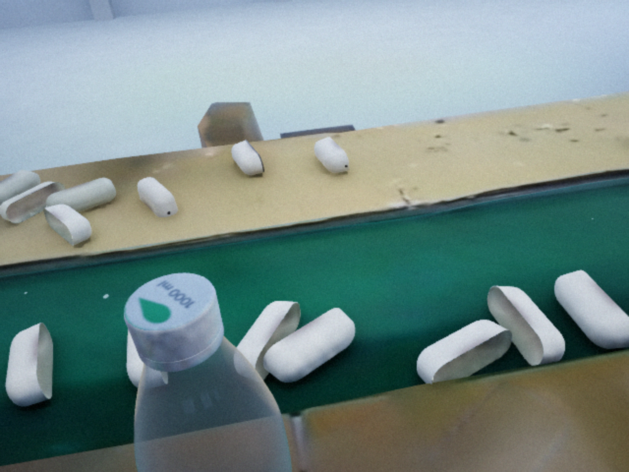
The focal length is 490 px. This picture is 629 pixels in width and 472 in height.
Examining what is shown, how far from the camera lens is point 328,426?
1.474 ft

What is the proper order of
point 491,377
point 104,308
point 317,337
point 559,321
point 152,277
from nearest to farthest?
1. point 491,377
2. point 317,337
3. point 559,321
4. point 104,308
5. point 152,277

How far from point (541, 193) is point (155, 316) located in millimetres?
770

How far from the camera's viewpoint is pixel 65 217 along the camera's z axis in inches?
29.55

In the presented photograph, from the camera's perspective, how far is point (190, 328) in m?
0.185

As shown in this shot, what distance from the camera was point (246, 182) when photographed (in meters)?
0.889

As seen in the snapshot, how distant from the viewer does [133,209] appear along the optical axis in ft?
2.732

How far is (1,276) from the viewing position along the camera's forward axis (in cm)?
73.0

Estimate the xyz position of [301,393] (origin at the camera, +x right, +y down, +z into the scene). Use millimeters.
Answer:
(-14, 162, 507)

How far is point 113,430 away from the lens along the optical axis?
487mm

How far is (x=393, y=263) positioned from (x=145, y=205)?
0.436 m

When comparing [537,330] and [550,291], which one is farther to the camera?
[550,291]

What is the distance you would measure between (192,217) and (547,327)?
536 millimetres

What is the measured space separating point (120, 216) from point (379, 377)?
52.2 centimetres

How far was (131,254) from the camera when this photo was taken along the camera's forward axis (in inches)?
29.18

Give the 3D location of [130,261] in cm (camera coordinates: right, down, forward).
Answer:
(-27.5, 3.7, 73.9)

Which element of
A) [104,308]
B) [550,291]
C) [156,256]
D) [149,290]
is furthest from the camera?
[156,256]

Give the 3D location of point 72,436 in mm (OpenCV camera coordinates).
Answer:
(-238, 196, 485)

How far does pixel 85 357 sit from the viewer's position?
0.575m

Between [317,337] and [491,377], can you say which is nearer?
[491,377]

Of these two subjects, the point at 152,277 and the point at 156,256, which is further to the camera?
the point at 156,256

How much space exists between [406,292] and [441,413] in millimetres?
199

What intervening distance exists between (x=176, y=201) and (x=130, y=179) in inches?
5.98
